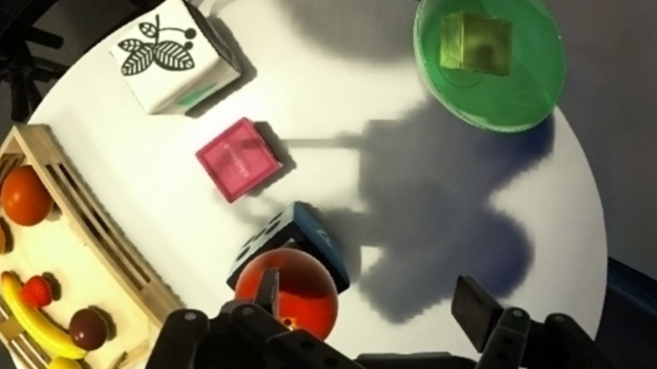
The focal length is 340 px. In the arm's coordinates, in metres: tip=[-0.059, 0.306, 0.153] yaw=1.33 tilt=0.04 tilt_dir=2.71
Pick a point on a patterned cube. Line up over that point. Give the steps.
Patterned cube: pixel (182, 49)
Going straight down, the gripper lands at: (335, 205)
Error right in the picture ~ -0.132 m
Error up in the picture ~ 0.136 m
Picture right, in the arm's axes = (cos(yaw), sin(yaw)) = (cos(1.33), sin(1.33)) = (0.238, 0.971)
Picture up, in the arm's axes = (-sin(yaw), cos(yaw)) = (-0.971, 0.238)
Move = error right * picture right + error up * picture up = -0.132 * (0.238, 0.971) + 0.136 * (-0.971, 0.238) = (-0.163, -0.096) m
New position = tip + move = (-0.059, 0.306) + (-0.163, -0.096) = (-0.222, 0.210) m
Distance to move = sqrt((-0.163)**2 + (-0.096)**2) = 0.189 m
Lined up before moving (within 0.02 m)? 0.189 >= 0.02, so no
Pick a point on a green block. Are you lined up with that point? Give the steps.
Green block: pixel (465, 53)
Going straight down, the gripper lands at: (335, 205)
Error right in the picture ~ 0.103 m
Error up in the picture ~ 0.155 m
Picture right, in the arm's axes = (cos(yaw), sin(yaw)) = (cos(1.33), sin(1.33)) = (0.238, 0.971)
Picture up, in the arm's axes = (-sin(yaw), cos(yaw)) = (-0.971, 0.238)
Move = error right * picture right + error up * picture up = 0.103 * (0.238, 0.971) + 0.155 * (-0.971, 0.238) = (-0.126, 0.137) m
New position = tip + move = (-0.059, 0.306) + (-0.126, 0.137) = (-0.185, 0.443) m
Distance to move = sqrt((-0.126)**2 + 0.137**2) = 0.186 m
Lined up (within 0.02 m)? 0.186 >= 0.02, so no
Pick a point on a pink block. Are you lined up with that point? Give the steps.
Pink block: pixel (242, 164)
Going straight down, the gripper lands at: (335, 205)
Error right in the picture ~ -0.086 m
Error up in the picture ~ 0.043 m
Picture right, in the arm's axes = (cos(yaw), sin(yaw)) = (cos(1.33), sin(1.33)) = (0.238, 0.971)
Picture up, in the arm's axes = (-sin(yaw), cos(yaw)) = (-0.971, 0.238)
Move = error right * picture right + error up * picture up = -0.086 * (0.238, 0.971) + 0.043 * (-0.971, 0.238) = (-0.062, -0.073) m
New position = tip + move = (-0.059, 0.306) + (-0.062, -0.073) = (-0.121, 0.233) m
Distance to move = sqrt((-0.062)**2 + (-0.073)**2) = 0.096 m
Lined up (within 0.02 m)? 0.096 >= 0.02, so no
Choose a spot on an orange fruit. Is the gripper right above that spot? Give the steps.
Orange fruit: pixel (22, 187)
Going straight down, the gripper lands at: (335, 205)
Error right in the picture ~ -0.330 m
Error up in the picture ~ 0.023 m
Picture right, in the arm's axes = (cos(yaw), sin(yaw)) = (cos(1.33), sin(1.33)) = (0.238, 0.971)
Picture up, in the arm's axes = (-sin(yaw), cos(yaw)) = (-0.971, 0.238)
Move = error right * picture right + error up * picture up = -0.330 * (0.238, 0.971) + 0.023 * (-0.971, 0.238) = (-0.101, -0.315) m
New position = tip + move = (-0.059, 0.306) + (-0.101, -0.315) = (-0.160, -0.009) m
Distance to move = sqrt((-0.101)**2 + (-0.315)**2) = 0.331 m
Lined up (within 0.02 m)? 0.331 >= 0.02, so no
